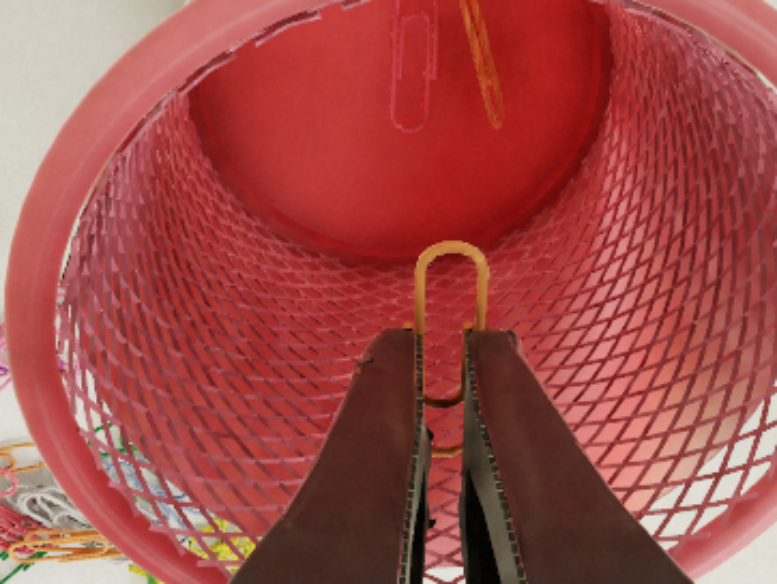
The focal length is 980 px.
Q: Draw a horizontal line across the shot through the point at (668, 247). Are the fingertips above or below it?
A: below
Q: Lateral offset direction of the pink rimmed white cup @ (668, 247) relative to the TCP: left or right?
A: right
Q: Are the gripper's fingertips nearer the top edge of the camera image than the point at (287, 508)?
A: yes
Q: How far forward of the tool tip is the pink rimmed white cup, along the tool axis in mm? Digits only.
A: 45
